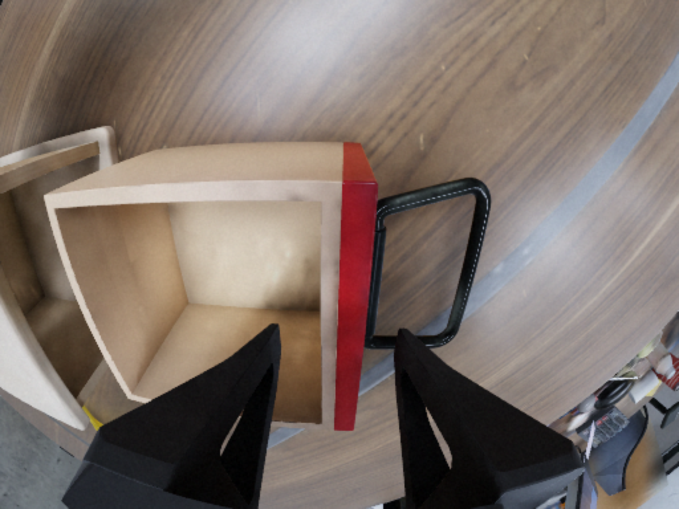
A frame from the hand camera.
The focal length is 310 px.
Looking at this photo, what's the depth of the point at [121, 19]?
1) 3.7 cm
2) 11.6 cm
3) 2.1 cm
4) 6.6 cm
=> 2)
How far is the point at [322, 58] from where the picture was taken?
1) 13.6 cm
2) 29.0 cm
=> 1)
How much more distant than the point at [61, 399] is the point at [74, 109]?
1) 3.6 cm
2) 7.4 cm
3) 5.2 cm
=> 1)
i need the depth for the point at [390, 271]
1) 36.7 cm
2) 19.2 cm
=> 2)
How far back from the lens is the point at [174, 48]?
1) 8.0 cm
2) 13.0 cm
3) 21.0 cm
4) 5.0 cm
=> 2)
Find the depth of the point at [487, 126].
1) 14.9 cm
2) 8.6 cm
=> 1)
